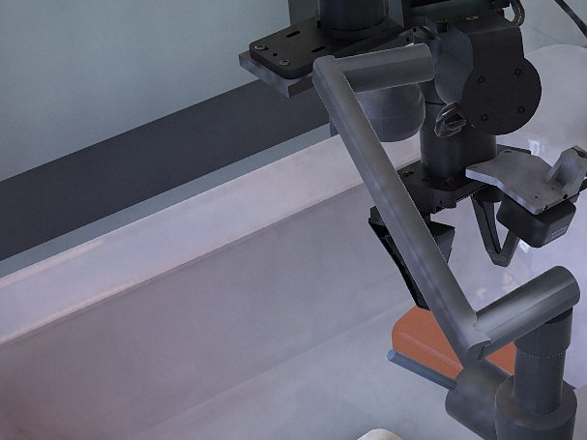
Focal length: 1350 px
Operator: Let me know the depth of the dark grey tap at [520, 422]. In centimeters, please.
Robot: Around 76.9 cm.
Operator: What's the depth of point [381, 32] in this frame (centimeters)?
Robot: Around 125.8 cm.
Operator: What's the z-distance of point [341, 288] from the camera (centimeters)?
Robot: Around 112.1 cm.
Operator: the depth at point [187, 138] (centimeters)?
Robot: Around 235.9 cm.
Operator: Estimate how far from the lens point [50, 422] is. In centimeters, please.
Robot: Around 101.5 cm.
Operator: Please tell me whether point [79, 210] or point [384, 390] is farther from the camera.
Robot: Point [79, 210].
